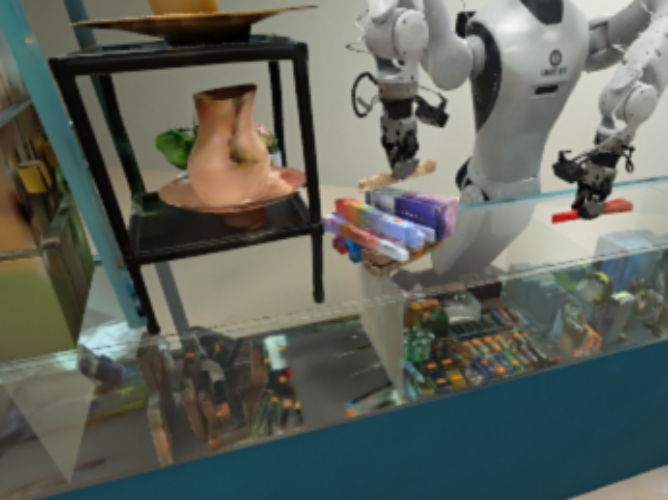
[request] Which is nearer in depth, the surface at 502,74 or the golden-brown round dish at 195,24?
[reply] golden-brown round dish at 195,24
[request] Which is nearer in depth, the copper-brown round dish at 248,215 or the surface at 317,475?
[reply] copper-brown round dish at 248,215
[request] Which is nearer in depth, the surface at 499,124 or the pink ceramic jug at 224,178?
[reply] pink ceramic jug at 224,178
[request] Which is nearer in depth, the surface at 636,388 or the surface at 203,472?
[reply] surface at 203,472
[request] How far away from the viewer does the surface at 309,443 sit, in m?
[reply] 0.942
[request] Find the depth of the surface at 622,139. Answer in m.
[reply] 0.978
